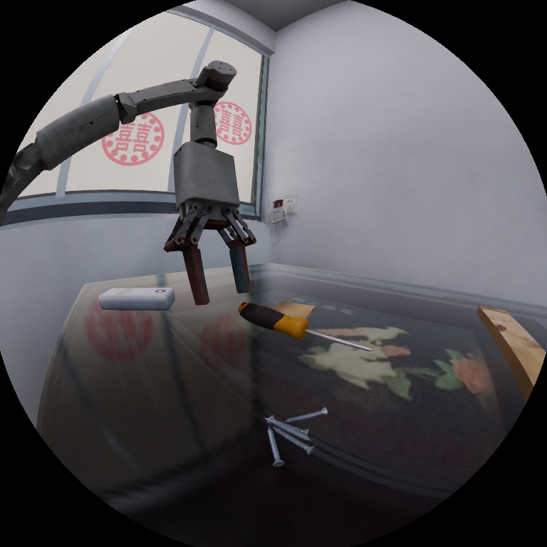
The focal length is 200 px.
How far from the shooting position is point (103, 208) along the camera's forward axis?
48.6 centimetres

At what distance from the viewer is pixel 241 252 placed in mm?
252

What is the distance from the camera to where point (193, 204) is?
0.193 m

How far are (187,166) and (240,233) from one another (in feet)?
0.359

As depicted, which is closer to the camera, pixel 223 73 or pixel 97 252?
pixel 223 73

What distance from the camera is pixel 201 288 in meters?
0.195

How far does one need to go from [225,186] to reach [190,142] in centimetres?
7.5

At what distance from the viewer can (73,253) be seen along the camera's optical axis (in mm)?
395

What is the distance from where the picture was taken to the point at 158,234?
625 millimetres

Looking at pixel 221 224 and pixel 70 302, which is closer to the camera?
pixel 221 224

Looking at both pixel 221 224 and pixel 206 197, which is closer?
pixel 206 197

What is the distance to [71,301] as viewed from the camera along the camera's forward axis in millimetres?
398

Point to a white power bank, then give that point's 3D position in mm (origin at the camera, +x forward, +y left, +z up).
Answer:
(122, 298), at (271, 264, -43)

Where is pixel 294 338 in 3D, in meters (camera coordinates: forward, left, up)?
(0.227, -0.025, -0.079)

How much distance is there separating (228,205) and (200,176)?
5.5 cm

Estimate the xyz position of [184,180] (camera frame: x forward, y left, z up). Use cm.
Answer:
(18.9, 10.2, 10.6)

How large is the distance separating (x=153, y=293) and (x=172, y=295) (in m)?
0.036

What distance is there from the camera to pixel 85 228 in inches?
16.44

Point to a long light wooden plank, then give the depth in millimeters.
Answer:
(486, 314), 202 millimeters
